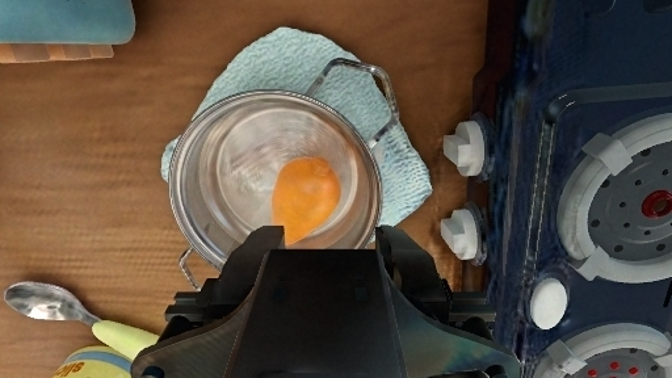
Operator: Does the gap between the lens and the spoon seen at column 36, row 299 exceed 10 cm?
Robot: Yep
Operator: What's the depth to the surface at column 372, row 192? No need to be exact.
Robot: 17 cm
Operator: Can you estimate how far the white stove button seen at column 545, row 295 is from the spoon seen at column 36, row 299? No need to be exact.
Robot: 30 cm
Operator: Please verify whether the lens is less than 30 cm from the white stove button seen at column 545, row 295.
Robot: Yep
